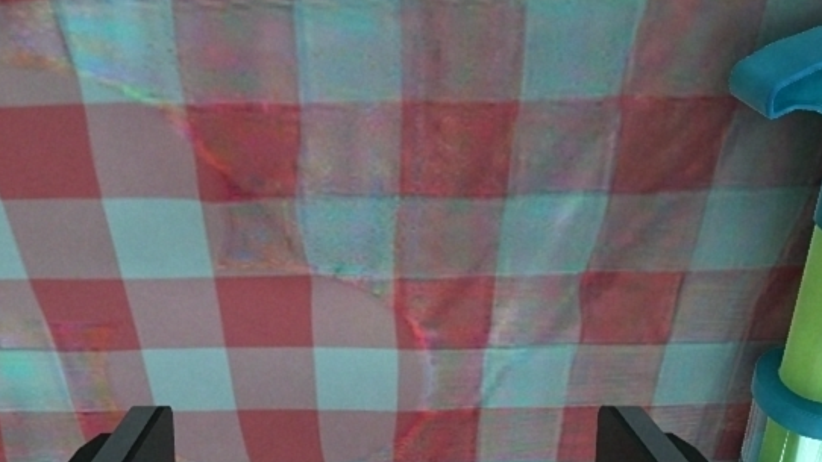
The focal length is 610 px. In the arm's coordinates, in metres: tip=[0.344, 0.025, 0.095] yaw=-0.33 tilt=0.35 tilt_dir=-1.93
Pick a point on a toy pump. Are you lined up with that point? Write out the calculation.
Toy pump: pixel (784, 430)
Spot straight below the gripper: (380, 234)
Error right in the picture ≈ 0.132 m
Error up in the picture ≈ -0.059 m
Picture right, in the arm's axes = (cos(yaw), sin(yaw)) = (cos(-0.33), sin(-0.33)) = (0.946, -0.324)
Picture up, in the arm's axes = (-sin(yaw), cos(yaw)) = (0.324, 0.946)
Move = error right × picture right + error up × picture up = 0.132 × (0.946, -0.324) + (-0.059) × (0.324, 0.946) = (0.106, -0.099) m
Goal = tip + move = (0.344, 0.025) + (0.106, -0.099) = (0.450, -0.074) m
Length of the move = √(0.106² + (-0.099)²) = 0.145 m
Lined up (within 0.02 m)? 0.145 ≥ 0.02, so no
